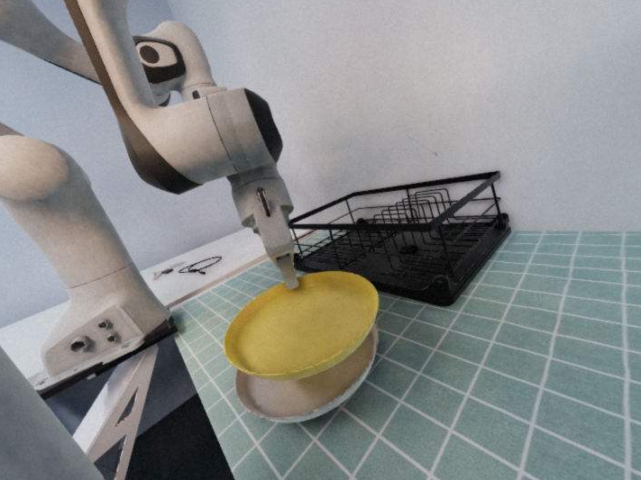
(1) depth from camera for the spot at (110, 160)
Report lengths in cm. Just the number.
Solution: 114.2
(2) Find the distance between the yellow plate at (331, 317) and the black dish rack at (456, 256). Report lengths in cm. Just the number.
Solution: 30.8
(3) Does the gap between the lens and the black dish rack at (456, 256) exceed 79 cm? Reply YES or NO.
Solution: NO.
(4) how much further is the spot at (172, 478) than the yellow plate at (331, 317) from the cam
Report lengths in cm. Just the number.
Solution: 70.3
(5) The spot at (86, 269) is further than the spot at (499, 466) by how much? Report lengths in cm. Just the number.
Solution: 25.3
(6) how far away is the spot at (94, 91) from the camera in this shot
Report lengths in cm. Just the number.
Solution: 109.7
